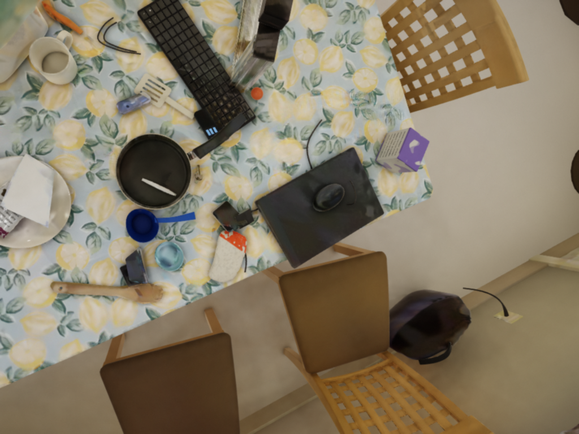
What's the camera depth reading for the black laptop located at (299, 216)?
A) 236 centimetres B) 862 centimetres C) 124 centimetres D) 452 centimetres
C
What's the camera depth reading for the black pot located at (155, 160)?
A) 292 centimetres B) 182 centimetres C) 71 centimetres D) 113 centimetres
D
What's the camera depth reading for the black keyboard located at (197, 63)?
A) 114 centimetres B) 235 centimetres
A
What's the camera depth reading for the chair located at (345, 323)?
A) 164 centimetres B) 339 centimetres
A
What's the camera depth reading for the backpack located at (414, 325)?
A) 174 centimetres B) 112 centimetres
A
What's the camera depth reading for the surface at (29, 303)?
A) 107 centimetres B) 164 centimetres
A
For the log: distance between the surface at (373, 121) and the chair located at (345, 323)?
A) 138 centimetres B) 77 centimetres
B
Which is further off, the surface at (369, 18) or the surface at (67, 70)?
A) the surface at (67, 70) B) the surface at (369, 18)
B
